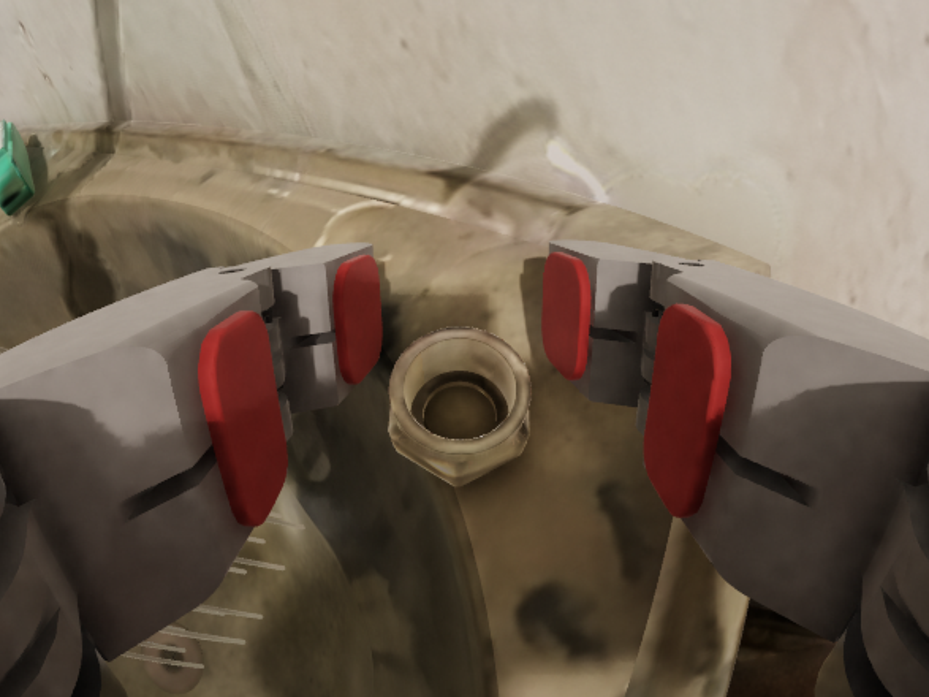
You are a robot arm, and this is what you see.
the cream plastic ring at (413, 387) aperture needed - 1.4in
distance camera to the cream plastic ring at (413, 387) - 5.7in
